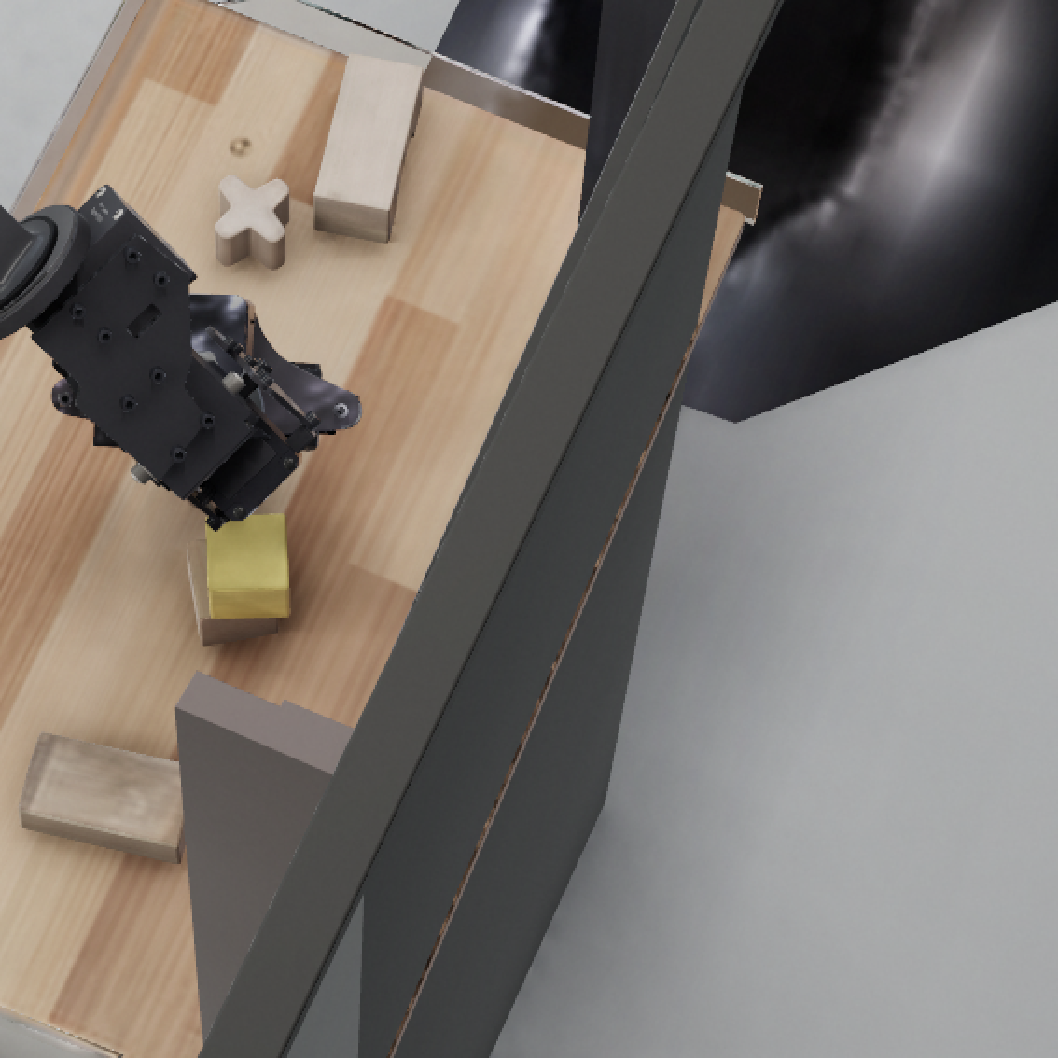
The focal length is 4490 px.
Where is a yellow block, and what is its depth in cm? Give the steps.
Position in the image: (262, 555)
Opposite edges: (207, 568), (288, 565)
Size in the image = sqrt((288 - 207)^2 + (568 - 565)^2) = 81 px
Physical size ≈ 2.8 cm
Depth = focal length * physical size / size in the image = 4490 * 2.8 / 81 = 155.2 cm
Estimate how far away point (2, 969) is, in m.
1.540
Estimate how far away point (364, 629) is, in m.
1.590
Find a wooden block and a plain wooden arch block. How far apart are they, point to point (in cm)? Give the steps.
Wooden block: at (101, 801), depth ≈ 154.0 cm
Plain wooden arch block: at (394, 105), depth ≈ 163.7 cm
Offset in the image plane ≈ 26.7 cm
Depth offset = 163.7 - 154.0 = 9.7 cm
Total distance = sqrt(offset in the image plane^2 + depth offset^2) = sqrt(26.7^2 + 9.7^2) = 28.4 cm
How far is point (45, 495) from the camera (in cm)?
160.6
